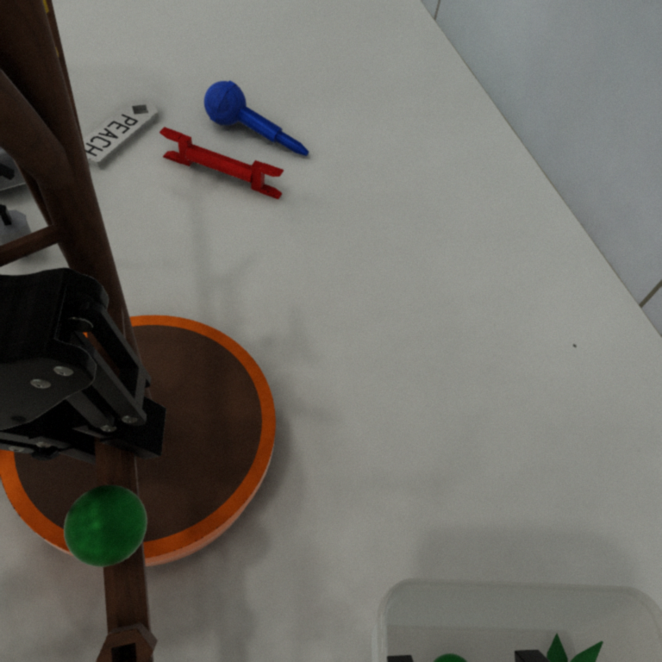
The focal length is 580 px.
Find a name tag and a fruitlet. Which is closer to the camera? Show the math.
Name tag: pixel (106, 134), depth ≈ 45.4 cm
Fruitlet: pixel (90, 534), depth ≈ 15.3 cm
Depths: 15.3 < 45.4
Closer to the camera: fruitlet
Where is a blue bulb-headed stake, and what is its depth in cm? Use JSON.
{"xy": [227, 103], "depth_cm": 45.9}
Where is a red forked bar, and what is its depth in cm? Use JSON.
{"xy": [212, 159], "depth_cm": 43.5}
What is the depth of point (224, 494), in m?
0.28
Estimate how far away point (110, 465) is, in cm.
18.8
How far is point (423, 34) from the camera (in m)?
0.61
